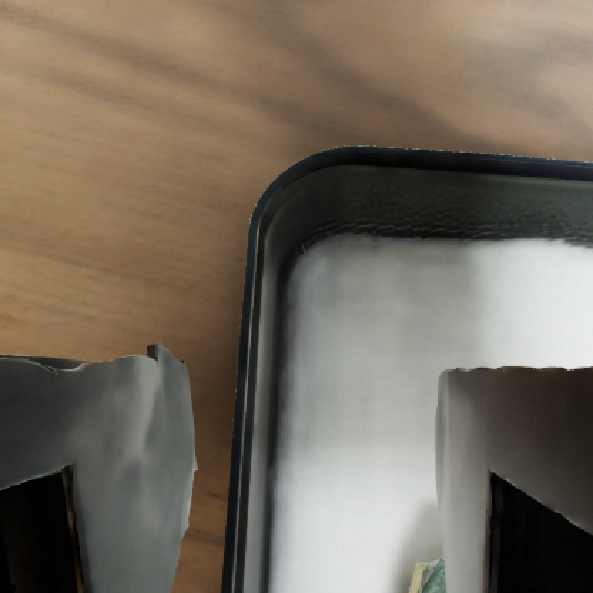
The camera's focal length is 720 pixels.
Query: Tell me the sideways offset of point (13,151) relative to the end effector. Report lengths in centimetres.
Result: That's 8.9 centimetres left.
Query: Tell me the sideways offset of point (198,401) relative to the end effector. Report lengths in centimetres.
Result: That's 3.3 centimetres left.
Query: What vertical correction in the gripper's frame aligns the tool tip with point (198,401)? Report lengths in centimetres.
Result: Go 2.8 centimetres down.
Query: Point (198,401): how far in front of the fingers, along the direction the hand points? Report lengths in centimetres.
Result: Something like 7.1 centimetres.
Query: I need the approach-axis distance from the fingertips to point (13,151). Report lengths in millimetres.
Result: Approximately 112 millimetres.
